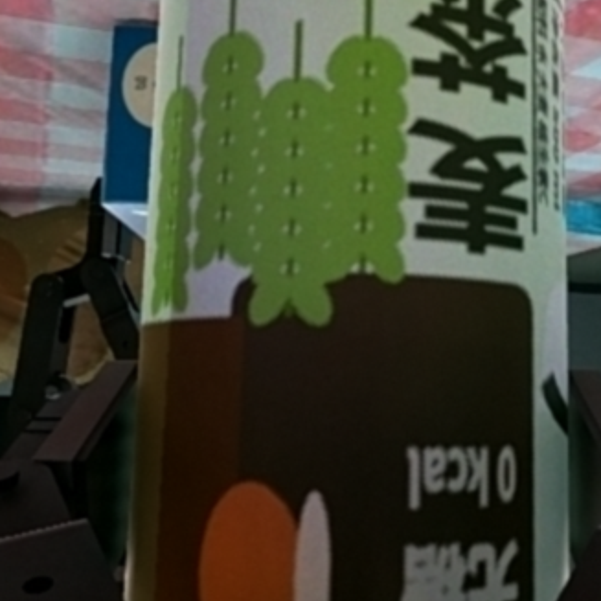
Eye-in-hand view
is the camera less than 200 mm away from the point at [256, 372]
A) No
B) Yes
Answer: B
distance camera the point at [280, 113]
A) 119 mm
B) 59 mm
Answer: A
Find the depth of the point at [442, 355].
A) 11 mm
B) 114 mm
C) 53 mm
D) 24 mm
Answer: B
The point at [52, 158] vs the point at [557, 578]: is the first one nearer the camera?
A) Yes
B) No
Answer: B
